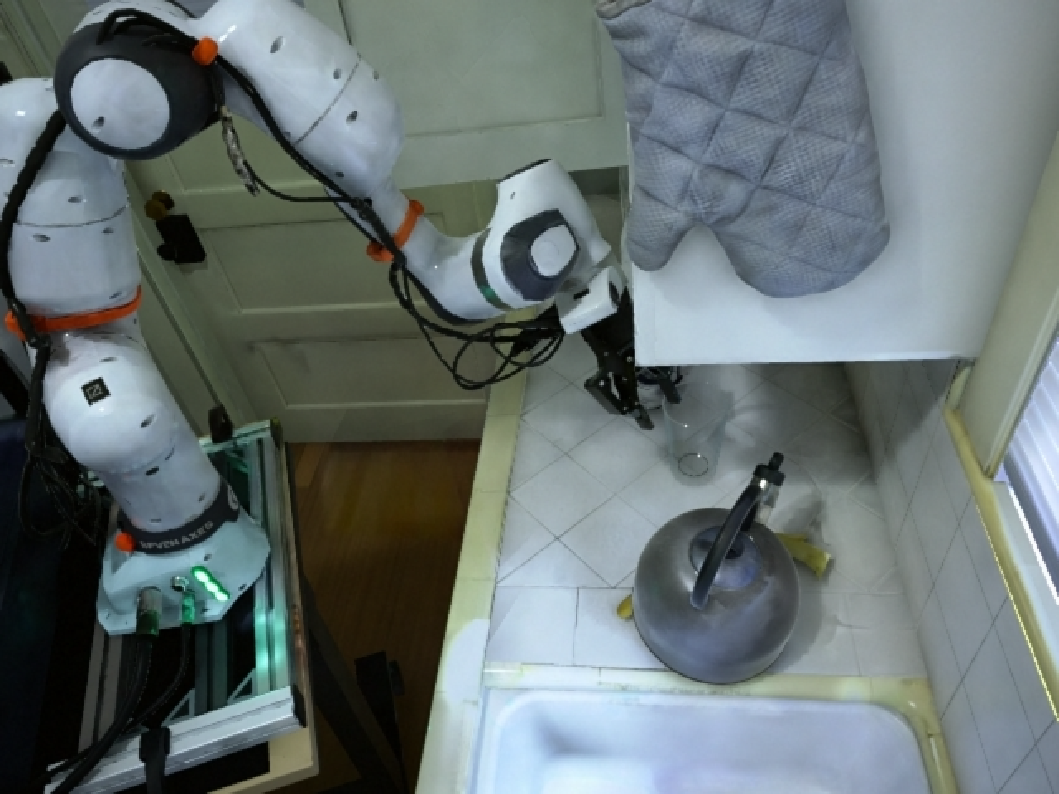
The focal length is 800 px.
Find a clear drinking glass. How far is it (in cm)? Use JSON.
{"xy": [700, 401], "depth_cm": 110.0}
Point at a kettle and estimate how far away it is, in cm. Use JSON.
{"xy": [680, 636], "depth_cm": 87.0}
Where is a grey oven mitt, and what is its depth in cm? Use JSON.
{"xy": [806, 167], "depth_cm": 59.1}
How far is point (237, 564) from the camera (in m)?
1.015
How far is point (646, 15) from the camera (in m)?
0.527
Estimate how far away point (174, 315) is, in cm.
208.9
